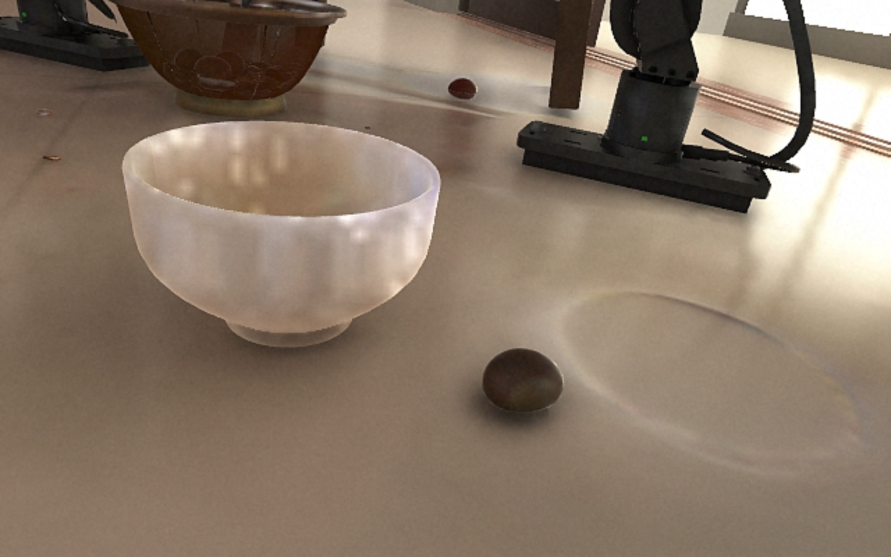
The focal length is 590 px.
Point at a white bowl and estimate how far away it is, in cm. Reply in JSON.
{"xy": [294, 226], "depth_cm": 17.6}
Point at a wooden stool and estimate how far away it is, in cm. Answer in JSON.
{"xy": [560, 96], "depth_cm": 70.0}
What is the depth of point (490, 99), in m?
0.740
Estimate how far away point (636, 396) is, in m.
0.233
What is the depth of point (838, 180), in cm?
59.8
